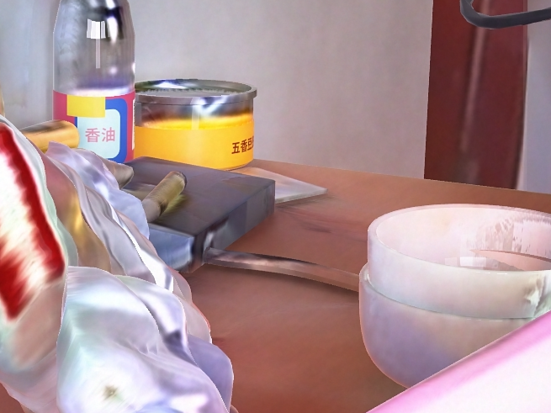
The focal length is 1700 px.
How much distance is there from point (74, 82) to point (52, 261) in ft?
1.809

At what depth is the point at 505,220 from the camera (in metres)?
0.854

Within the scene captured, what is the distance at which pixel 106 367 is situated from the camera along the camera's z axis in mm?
536

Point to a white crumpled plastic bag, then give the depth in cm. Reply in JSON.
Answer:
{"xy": [164, 366], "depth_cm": 56.0}

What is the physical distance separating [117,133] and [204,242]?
0.570 ft

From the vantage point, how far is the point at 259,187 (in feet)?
3.568

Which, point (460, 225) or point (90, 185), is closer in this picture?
point (460, 225)

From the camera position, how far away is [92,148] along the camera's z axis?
1.137 metres

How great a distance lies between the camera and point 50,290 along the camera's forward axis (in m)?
0.590

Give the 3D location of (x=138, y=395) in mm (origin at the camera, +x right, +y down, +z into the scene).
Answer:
(-44, 61, 549)

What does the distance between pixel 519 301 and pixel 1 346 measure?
25.3 centimetres

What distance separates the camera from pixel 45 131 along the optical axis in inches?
42.95

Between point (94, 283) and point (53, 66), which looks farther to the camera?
point (53, 66)

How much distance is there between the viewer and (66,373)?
54.4cm

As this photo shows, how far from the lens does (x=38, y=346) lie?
0.597 m

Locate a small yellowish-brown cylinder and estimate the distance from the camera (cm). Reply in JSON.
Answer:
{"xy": [172, 187], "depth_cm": 103.8}

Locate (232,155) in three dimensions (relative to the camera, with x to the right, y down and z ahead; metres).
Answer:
(-0.030, -0.036, 1.199)

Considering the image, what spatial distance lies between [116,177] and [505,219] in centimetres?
27.8

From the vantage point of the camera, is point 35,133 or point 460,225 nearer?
point 460,225
